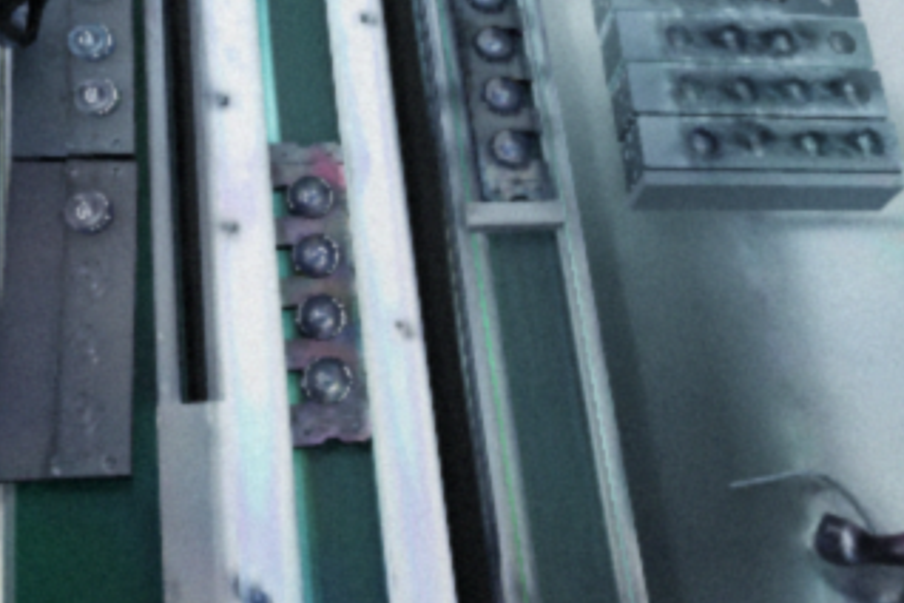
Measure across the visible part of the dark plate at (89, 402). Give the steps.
Actual size ≈ 10.2 cm
Opposite edges: (0, 320), (135, 323)
Apparent size = sqrt((135 - 0)^2 + (323 - 320)^2) = 135 px
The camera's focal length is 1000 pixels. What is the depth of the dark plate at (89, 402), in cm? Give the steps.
Distance = focal length * actual size / apparent size = 1000 * 10.2 / 135 = 75.6 cm
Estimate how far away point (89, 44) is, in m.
0.85
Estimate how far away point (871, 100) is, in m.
1.16
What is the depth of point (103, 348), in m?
0.78
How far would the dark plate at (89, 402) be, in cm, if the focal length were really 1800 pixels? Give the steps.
Distance = focal length * actual size / apparent size = 1800 * 10.2 / 135 = 136.0 cm
